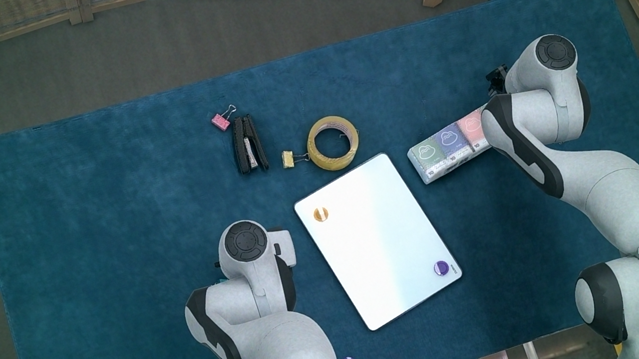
Q1. how wide the whiteboard near (373, 209) is?
A1. 0.7 ft

Q2. The yellow tape roll near (352, 135) — how wide is it in reality?
A2. 0.3 ft

Q3. What depth does the camera see the whiteboard near (373, 209) at?
A3. 7.7 ft

